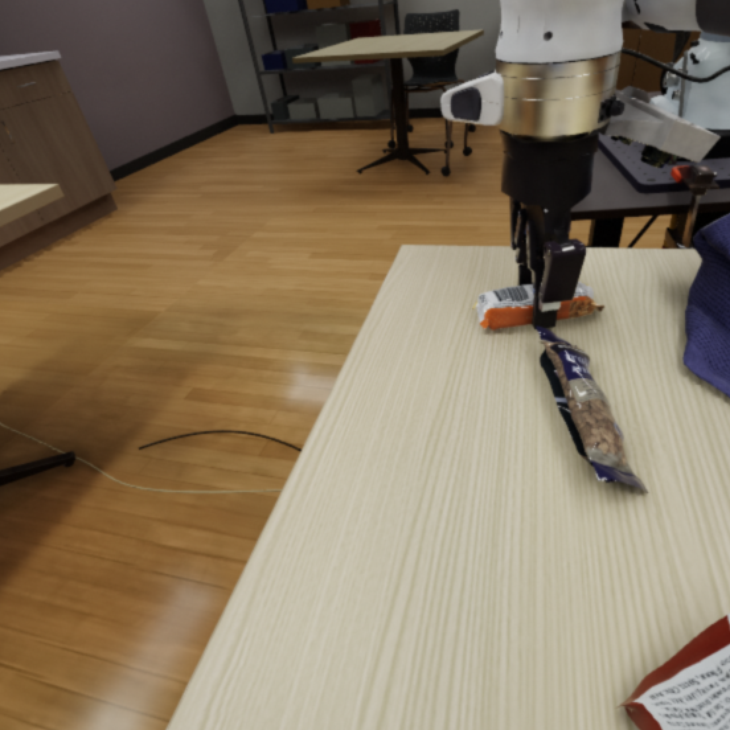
[INFO] larger camera distance the snack bar at 564,372 or pixel 236,673: the snack bar at 564,372
[INFO] pixel 40,693 distance to camera: 978 mm
[INFO] the snack bar at 564,372 to pixel 41,675 straight line: 1150 mm
[INFO] camera range to pixel 298,266: 2256 mm
[INFO] pixel 606,413 depth estimate: 323 mm
[INFO] pixel 192,409 distance from viewpoint: 1558 mm
[INFO] pixel 41,675 distance to camera: 1004 mm
[INFO] pixel 167,687 camera range: 943 mm
